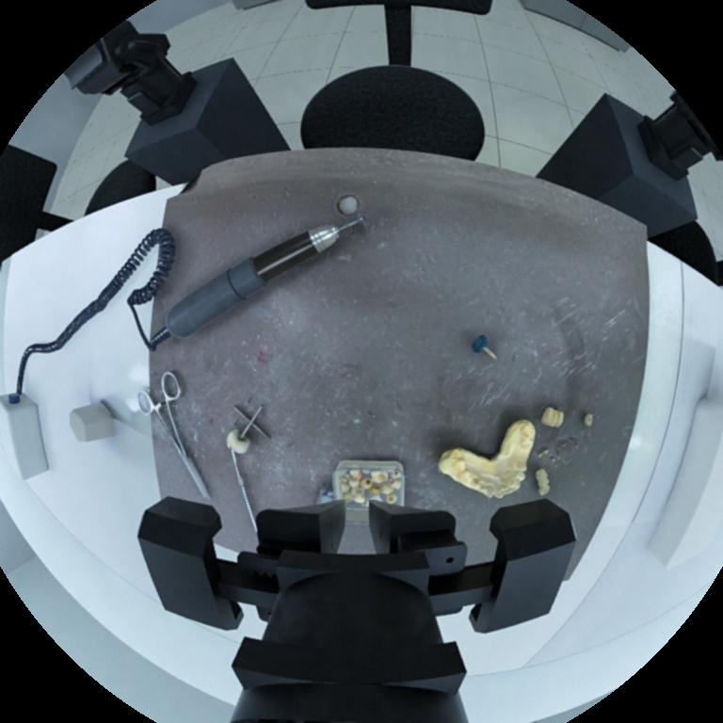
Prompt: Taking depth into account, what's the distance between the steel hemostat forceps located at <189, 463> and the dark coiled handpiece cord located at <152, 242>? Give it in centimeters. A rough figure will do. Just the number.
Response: 21

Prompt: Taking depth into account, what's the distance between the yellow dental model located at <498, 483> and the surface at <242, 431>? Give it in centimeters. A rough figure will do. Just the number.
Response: 20

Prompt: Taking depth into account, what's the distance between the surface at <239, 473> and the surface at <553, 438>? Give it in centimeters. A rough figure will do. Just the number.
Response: 26

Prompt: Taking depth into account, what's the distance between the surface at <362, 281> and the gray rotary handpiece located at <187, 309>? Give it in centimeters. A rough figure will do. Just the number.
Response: 13

